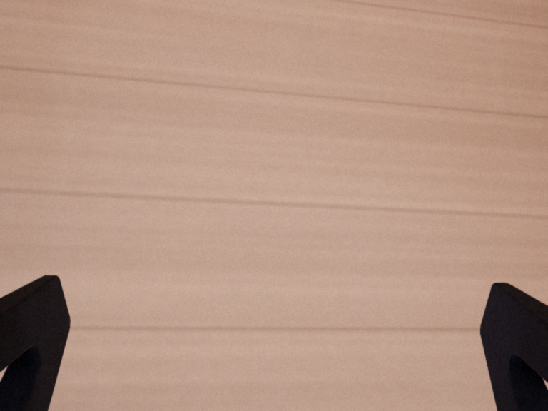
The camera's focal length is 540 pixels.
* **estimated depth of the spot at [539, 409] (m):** 0.098
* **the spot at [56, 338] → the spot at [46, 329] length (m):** 0.006
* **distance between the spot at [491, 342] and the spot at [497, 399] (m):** 0.011
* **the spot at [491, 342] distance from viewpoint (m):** 0.111
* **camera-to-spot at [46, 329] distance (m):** 0.106
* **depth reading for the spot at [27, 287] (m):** 0.103
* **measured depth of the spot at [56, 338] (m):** 0.111
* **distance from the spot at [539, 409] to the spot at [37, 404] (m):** 0.094
